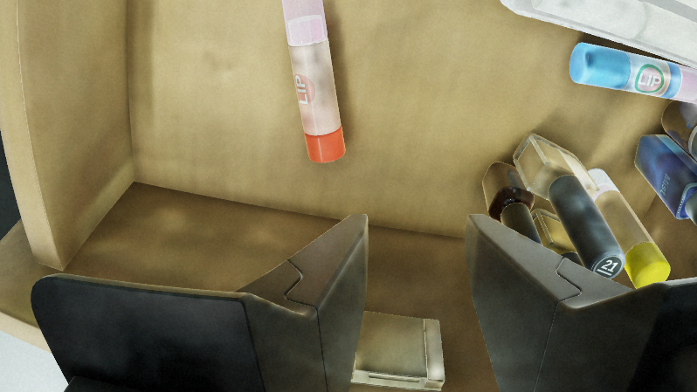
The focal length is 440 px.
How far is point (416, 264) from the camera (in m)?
0.207
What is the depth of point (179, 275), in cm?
16.5
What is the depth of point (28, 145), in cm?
11.6
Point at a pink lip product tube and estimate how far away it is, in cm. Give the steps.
Position in the image: (313, 92)
Edges: (298, 104), (337, 98)
Apparent size = √((337 - 298)² + (104 - 98)²) = 39 px
True size ≈ 1.6 cm
Distance from the camera = focal length × true size / apparent size = 440 × 1.6 / 39 = 18.1 cm
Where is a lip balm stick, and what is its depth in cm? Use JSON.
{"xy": [613, 73], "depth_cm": 17.1}
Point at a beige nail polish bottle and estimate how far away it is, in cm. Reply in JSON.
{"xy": [544, 165], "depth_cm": 17.9}
